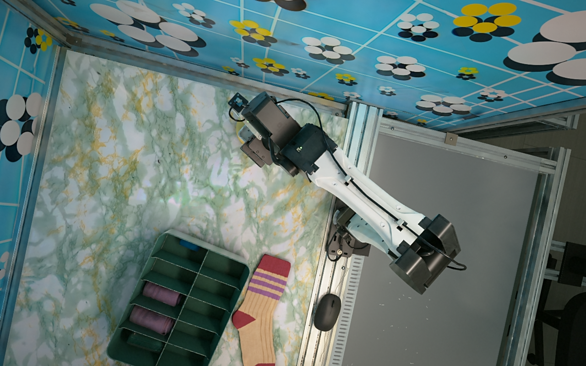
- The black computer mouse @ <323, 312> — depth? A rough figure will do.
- 86 centimeters.
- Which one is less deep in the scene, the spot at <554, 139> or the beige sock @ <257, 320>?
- The beige sock @ <257, 320>.
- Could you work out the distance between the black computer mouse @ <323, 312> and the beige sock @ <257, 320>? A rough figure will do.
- 17 centimeters.
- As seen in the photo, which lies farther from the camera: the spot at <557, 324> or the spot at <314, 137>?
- The spot at <557, 324>.
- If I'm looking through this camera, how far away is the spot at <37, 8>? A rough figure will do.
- 66 centimeters.
